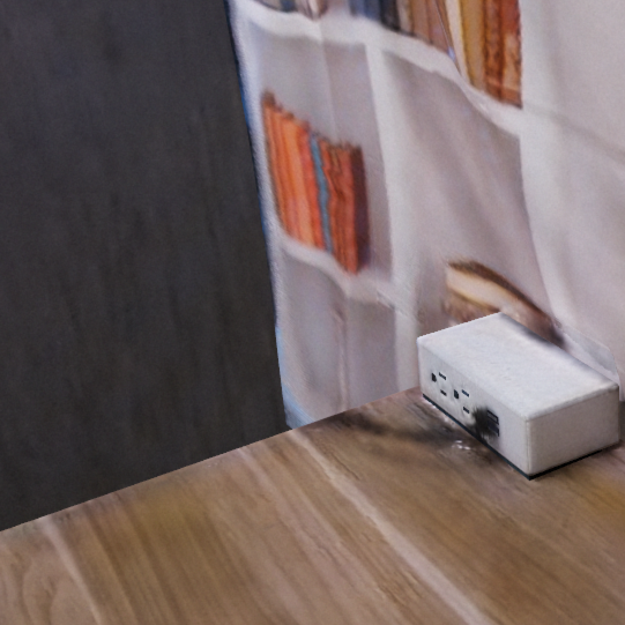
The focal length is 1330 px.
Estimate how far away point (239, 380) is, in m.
2.291
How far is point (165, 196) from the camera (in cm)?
209.8
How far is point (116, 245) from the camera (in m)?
2.078
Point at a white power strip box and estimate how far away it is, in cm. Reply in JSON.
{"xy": [520, 419], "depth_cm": 81.4}
